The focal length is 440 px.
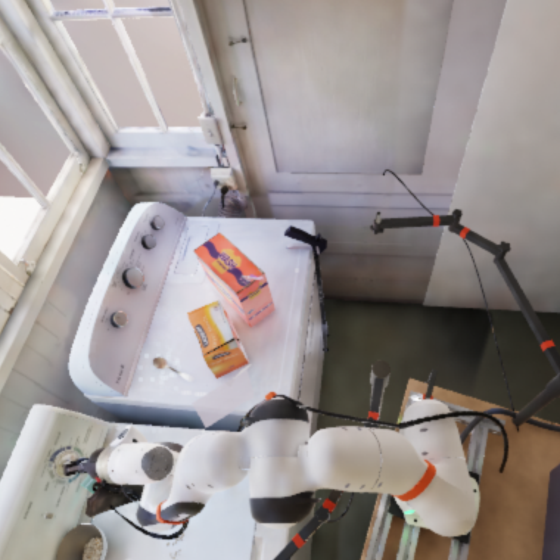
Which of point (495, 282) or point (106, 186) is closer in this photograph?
point (106, 186)

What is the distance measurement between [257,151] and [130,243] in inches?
22.22

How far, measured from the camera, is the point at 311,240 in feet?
4.96

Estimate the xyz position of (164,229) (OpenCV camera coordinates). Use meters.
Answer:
(-0.420, -0.186, 1.629)

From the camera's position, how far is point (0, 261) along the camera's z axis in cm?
133.2

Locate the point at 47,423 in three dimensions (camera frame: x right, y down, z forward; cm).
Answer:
(-60.4, 37.6, 117.5)

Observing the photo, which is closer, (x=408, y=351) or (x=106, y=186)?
(x=106, y=186)

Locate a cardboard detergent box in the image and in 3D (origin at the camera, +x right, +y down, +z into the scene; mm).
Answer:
[230,263], at (-145, -51, 1322)

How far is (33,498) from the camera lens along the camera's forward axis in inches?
43.35

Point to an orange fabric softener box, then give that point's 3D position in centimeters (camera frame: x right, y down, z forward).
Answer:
[220,352], at (-16.8, 20.8, 125.5)

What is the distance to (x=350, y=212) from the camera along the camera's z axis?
1839 millimetres

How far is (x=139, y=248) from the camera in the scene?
1522 mm

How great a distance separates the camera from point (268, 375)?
1.33 metres

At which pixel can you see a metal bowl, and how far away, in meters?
[77,537], 1.145 meters

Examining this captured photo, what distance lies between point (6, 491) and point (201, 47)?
127.7 cm

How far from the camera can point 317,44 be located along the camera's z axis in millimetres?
1264

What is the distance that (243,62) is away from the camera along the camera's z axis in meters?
1.34

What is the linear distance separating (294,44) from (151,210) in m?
0.73

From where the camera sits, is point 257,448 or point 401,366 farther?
point 401,366

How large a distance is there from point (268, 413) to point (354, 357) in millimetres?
1562
